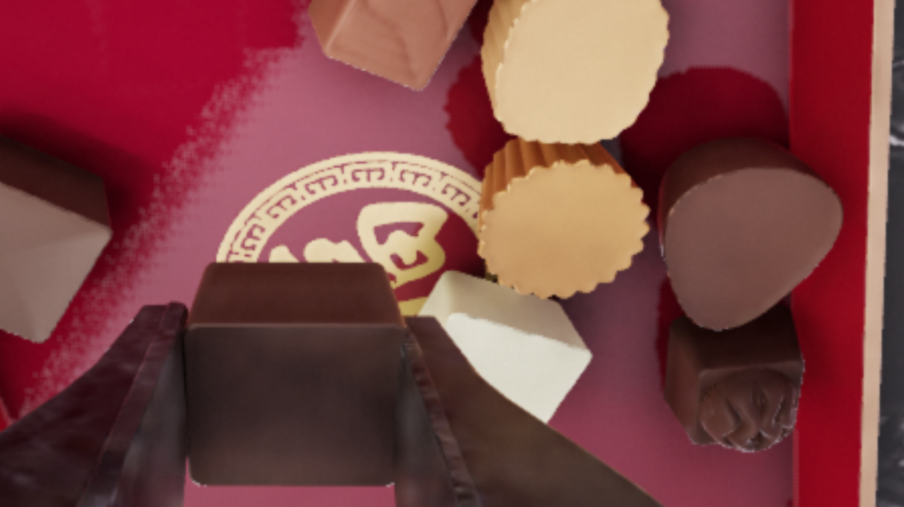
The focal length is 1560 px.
[INFO] sensor-to-round orange-tan chocolate at [530, 207] distance: 250 mm.
[INFO] the dark rounded chocolate at [763, 223] aperture needed: 30 mm.
[INFO] camera depth of the dark rounded chocolate at [763, 223]: 260 mm.
[INFO] the dark square chocolate at [334, 328] span across: 27 mm.
[INFO] farther from viewpoint the light tan fluted chocolate at [553, 61] vs the dark square chocolate at [334, 328]: The light tan fluted chocolate.
